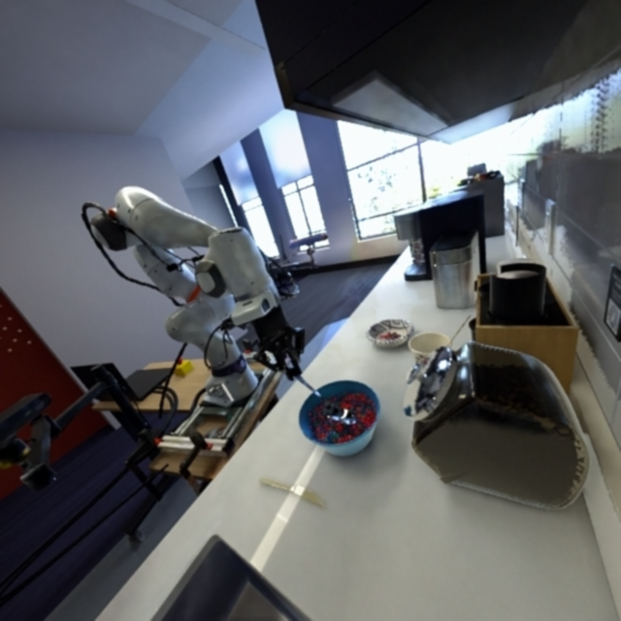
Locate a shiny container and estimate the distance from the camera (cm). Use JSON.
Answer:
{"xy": [497, 392], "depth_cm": 30.2}

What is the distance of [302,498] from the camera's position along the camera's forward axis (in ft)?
1.430

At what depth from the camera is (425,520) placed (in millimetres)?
356

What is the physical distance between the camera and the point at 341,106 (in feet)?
1.248

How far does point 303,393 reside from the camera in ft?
2.268

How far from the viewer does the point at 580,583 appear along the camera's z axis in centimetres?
26.8

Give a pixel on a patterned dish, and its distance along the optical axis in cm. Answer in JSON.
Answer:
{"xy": [392, 323], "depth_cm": 84.3}

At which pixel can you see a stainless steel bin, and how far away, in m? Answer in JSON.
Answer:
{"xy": [452, 289], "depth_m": 0.828}

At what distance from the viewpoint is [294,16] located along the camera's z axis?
0.293 meters

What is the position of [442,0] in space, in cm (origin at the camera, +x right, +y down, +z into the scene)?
(12.9, -30.2, 23.7)

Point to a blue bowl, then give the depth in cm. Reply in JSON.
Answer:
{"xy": [339, 389], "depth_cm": 59.2}

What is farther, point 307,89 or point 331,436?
point 331,436

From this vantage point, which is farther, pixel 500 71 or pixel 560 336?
pixel 500 71

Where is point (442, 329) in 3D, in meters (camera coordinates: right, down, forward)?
(0.418, 0.060, 0.768)

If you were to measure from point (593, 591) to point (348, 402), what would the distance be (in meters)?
0.382

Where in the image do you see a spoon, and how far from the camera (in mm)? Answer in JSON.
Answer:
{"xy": [339, 416], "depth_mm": 496}

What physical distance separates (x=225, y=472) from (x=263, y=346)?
289 millimetres

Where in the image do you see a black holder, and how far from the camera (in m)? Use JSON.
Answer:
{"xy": [519, 305], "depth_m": 0.372}

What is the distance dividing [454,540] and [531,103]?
113.9 cm

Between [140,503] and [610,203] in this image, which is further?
[140,503]

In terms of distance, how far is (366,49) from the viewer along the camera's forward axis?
27.7cm

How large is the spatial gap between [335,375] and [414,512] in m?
0.378

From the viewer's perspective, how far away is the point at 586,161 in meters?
0.348
